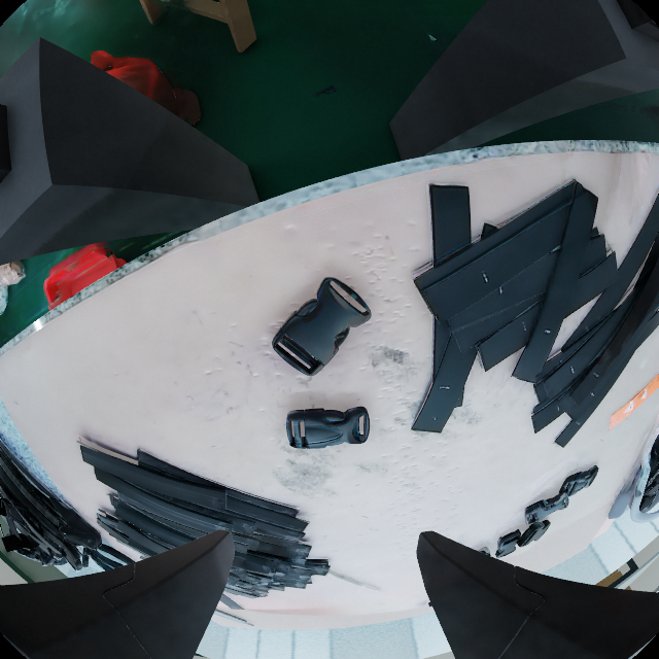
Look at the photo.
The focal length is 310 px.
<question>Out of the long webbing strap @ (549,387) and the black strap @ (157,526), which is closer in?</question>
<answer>long webbing strap</answer>
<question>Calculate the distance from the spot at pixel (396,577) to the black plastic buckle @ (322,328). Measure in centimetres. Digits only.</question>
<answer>29.6</answer>
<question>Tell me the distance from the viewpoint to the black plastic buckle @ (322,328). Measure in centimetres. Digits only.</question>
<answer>14.1</answer>
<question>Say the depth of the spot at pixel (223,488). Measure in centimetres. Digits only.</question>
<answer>18.7</answer>
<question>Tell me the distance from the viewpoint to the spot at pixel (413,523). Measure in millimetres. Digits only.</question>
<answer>212</answer>
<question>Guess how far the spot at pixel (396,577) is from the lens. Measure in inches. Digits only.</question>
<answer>9.8</answer>
